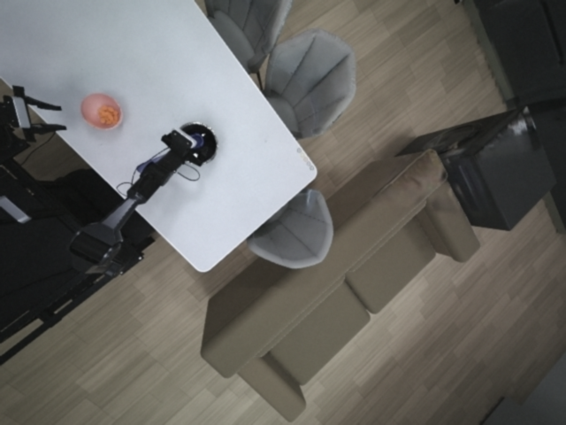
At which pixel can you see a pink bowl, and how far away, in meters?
(87, 102), 0.835 meters

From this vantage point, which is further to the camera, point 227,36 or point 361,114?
point 361,114

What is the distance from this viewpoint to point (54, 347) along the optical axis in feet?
5.137

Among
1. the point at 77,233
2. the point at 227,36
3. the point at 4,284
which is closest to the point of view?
the point at 77,233

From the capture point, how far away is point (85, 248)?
56.5 centimetres

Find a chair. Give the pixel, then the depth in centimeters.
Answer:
(292, 87), 124.2 centimeters

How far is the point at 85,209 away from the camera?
1.324m

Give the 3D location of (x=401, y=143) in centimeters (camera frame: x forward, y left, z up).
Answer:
(212.2, -113.6, 65.5)

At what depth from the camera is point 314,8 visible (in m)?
1.796

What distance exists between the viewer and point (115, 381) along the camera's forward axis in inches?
66.37

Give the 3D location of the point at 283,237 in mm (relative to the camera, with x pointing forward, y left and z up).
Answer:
(1209, -2, -137)

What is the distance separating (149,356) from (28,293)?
114.2 centimetres

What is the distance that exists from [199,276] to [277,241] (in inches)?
36.85

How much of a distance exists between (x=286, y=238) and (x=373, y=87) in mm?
1692

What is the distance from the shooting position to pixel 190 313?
1778mm

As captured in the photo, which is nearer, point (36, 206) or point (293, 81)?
point (36, 206)

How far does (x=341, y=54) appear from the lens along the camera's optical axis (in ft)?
3.221

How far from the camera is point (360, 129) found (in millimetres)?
1999

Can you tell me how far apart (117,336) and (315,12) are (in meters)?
2.953
